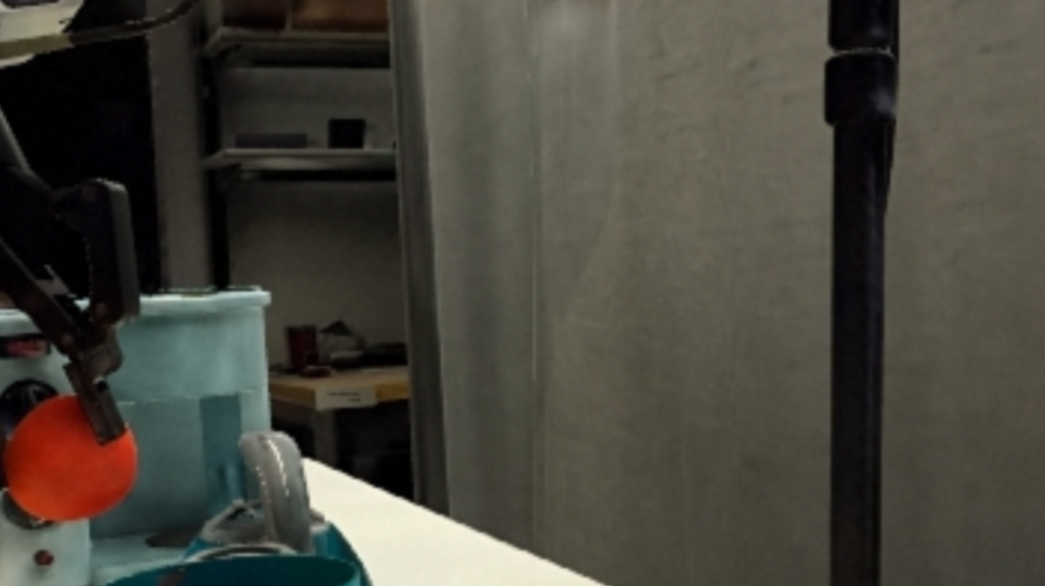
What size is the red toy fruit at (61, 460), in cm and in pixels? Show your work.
Physical span: about 5.2 cm
Opposite edges: (15, 430), (119, 499)
Apparent span = sqrt((119 - 15)^2 + (499 - 430)^2) = 125 px
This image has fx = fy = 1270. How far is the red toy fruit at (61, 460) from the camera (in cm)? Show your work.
Distance from the camera = focal length * physical span / apparent span = 1270 * 5.2 / 125 = 52.8 cm
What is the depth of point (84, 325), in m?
0.524
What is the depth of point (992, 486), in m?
1.093
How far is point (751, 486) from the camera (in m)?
1.384
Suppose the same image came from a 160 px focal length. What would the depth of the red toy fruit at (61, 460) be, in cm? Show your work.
Distance from the camera = focal length * physical span / apparent span = 160 * 5.2 / 125 = 6.7 cm
